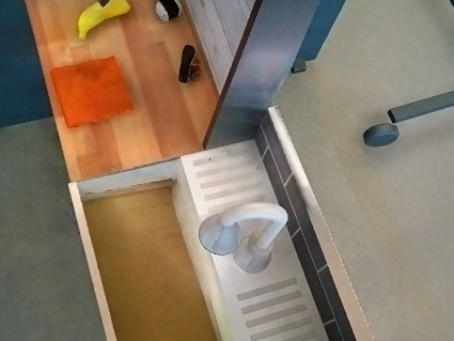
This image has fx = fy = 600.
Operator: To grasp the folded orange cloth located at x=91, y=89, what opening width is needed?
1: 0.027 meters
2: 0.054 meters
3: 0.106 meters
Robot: 3: 0.106 meters
